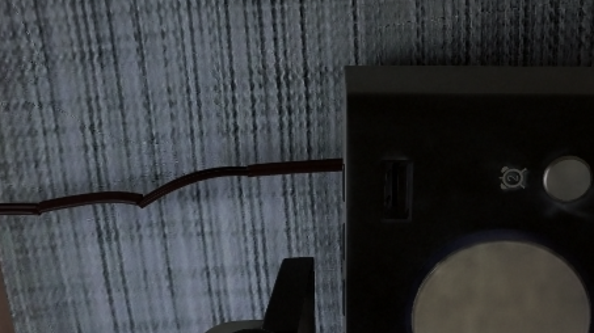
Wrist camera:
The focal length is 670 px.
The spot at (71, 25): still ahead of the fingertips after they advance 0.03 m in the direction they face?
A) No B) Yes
B
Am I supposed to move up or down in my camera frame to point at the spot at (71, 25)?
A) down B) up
B
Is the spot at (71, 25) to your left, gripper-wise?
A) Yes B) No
A
